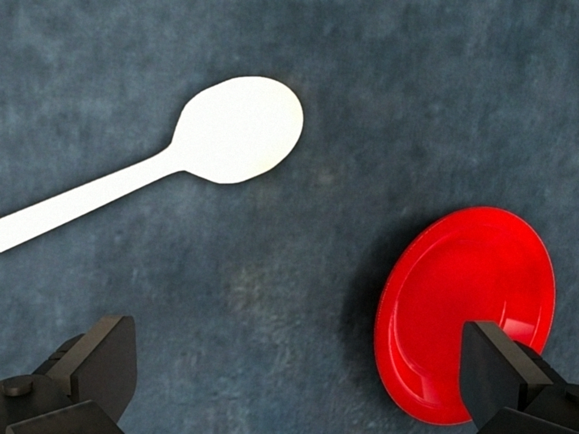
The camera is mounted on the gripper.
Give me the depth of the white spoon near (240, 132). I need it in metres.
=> 0.197 metres
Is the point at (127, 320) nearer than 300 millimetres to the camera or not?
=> yep
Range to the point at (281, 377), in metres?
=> 0.226 metres
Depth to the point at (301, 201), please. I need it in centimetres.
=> 21.6 centimetres
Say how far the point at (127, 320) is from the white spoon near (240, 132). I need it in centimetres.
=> 8.4 centimetres
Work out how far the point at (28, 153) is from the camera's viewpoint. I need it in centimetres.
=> 17.5 centimetres
